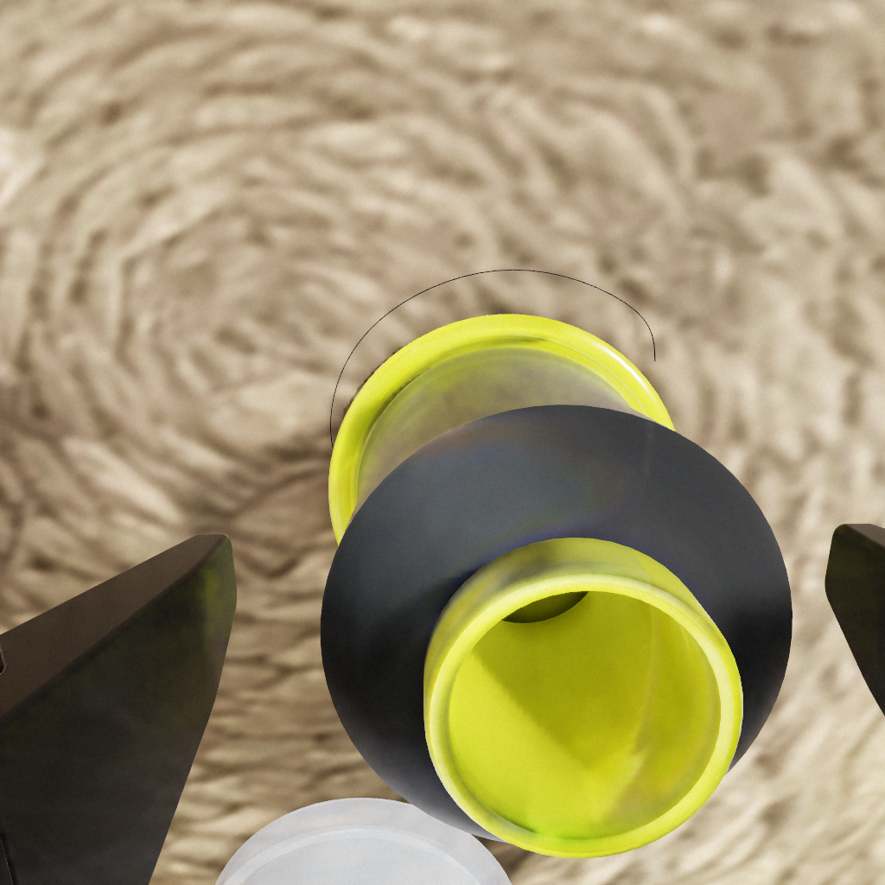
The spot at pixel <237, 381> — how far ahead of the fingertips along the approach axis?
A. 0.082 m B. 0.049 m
B

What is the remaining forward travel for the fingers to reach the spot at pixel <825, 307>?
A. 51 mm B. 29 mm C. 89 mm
A

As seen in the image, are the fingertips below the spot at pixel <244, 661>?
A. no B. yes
A

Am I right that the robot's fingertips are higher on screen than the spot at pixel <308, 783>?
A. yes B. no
A

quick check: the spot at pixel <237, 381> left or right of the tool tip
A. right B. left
B

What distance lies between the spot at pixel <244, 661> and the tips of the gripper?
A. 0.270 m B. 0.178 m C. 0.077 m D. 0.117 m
C

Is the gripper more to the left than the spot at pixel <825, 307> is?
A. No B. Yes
B

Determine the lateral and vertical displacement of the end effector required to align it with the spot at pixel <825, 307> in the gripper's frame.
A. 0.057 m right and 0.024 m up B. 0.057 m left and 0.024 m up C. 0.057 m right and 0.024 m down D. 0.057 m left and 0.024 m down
A

